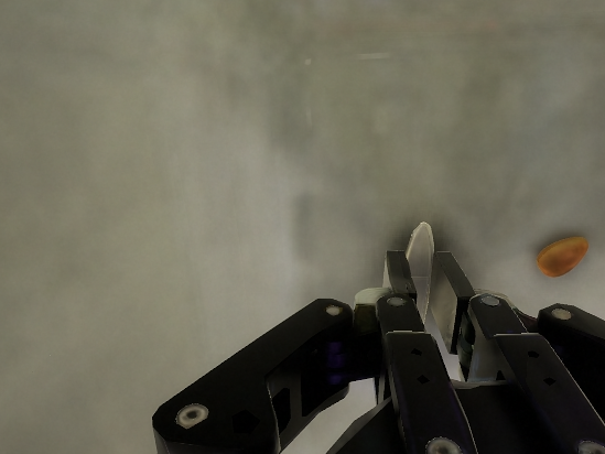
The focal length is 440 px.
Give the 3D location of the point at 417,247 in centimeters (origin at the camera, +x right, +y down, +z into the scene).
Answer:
(4.4, 0.8, 16.3)

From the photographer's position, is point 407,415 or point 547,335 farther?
point 547,335

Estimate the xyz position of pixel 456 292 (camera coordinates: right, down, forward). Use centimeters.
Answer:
(4.8, 2.1, 13.2)

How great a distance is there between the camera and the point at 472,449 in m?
0.068

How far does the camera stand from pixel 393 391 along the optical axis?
0.085 meters

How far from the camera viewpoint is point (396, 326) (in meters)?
0.110

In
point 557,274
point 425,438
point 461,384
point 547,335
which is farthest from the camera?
point 557,274

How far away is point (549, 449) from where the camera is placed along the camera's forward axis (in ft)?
0.231

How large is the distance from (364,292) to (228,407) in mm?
65

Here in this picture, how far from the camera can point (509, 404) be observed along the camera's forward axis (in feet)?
0.282

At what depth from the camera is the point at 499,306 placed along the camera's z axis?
11.8 centimetres

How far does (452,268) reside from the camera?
14.8 centimetres

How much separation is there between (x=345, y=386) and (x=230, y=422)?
0.160 ft

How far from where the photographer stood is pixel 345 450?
3.06 inches

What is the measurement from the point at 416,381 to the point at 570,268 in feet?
0.366

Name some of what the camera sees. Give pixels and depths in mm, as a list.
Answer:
- almond [554,267]: 159 mm

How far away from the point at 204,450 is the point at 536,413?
0.199ft

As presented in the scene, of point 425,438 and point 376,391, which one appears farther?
point 376,391
